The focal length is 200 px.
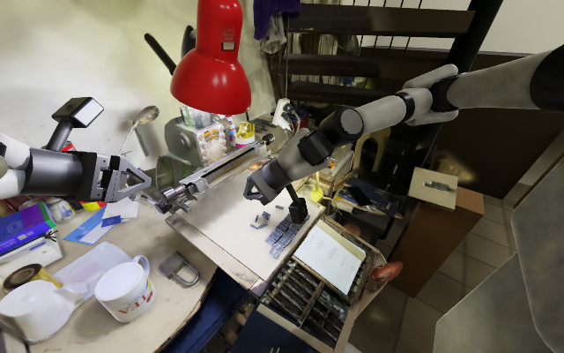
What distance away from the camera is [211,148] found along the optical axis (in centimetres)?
52.3

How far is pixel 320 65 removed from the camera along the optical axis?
3.369 ft

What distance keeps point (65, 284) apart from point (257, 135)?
91.6cm

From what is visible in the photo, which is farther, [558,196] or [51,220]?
[51,220]

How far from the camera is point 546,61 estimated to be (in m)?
0.258

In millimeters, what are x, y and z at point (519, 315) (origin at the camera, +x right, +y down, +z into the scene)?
(263, 154, 226)

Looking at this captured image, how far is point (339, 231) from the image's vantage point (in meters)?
1.013

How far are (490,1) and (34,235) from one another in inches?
69.46

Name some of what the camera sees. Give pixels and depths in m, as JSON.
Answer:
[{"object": "white mug", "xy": [134, 300], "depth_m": 0.432}, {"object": "blue white leaflet", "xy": [89, 229], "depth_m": 0.656}, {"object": "white printed sheet", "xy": [314, 254], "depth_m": 0.851}, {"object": "red desk lamp", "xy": [209, 77], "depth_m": 0.260}, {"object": "blue box", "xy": [37, 220], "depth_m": 0.557}]

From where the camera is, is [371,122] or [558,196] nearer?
[558,196]

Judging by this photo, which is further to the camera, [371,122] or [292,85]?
[292,85]

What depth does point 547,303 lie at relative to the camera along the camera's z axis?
163 millimetres

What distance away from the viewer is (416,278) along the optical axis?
49.39 inches

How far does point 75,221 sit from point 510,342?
105.4 cm

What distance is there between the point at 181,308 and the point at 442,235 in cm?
118.9

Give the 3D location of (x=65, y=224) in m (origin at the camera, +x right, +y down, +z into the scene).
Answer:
(-0.715, 0.159, 0.674)

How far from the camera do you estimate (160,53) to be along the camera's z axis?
60.7 centimetres

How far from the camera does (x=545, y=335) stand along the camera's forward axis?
16.0 centimetres
